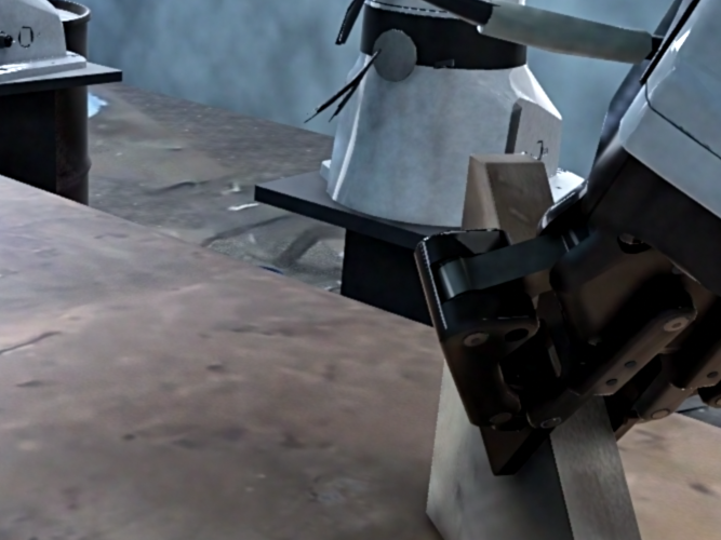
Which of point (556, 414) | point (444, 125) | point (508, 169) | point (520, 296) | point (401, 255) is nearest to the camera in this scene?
point (520, 296)

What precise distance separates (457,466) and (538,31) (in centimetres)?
21.7

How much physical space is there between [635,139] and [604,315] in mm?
113

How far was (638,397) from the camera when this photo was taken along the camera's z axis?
304mm

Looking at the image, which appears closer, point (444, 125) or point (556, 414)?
point (556, 414)

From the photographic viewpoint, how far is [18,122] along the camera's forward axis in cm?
114.1

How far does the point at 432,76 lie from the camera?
0.704 m

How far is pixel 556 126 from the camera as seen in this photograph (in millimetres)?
818

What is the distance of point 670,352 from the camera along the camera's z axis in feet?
0.913

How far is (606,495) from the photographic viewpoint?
304mm

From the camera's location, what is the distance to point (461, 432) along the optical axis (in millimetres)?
366

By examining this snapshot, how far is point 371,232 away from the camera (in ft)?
2.389

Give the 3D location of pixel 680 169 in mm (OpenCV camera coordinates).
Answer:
(42, -13, 141)

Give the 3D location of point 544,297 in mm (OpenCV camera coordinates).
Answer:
(50, 8, 286)

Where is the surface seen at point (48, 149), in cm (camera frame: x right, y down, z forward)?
(-35.3, -13.6, 118.3)

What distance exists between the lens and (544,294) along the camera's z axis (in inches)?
11.28

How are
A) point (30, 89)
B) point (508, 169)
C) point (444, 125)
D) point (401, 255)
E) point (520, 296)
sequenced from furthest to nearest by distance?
point (30, 89), point (401, 255), point (444, 125), point (508, 169), point (520, 296)

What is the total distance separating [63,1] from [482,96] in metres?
1.664

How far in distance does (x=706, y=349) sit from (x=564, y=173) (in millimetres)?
612

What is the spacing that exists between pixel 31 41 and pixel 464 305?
0.998 m

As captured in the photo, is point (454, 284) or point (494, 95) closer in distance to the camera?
point (454, 284)

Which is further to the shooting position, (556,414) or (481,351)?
(556,414)

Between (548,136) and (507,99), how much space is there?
0.332ft
